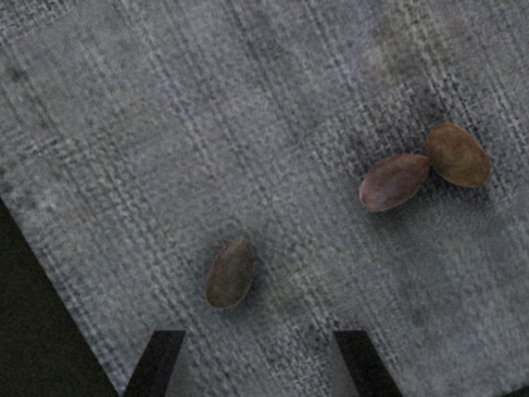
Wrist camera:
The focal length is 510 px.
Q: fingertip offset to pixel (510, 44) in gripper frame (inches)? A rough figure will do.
2 inches right / 3 inches up / 1 inch forward
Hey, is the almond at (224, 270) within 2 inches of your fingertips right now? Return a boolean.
true
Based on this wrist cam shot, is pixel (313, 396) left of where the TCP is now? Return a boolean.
false
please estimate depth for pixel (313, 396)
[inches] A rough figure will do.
approximately 5 inches
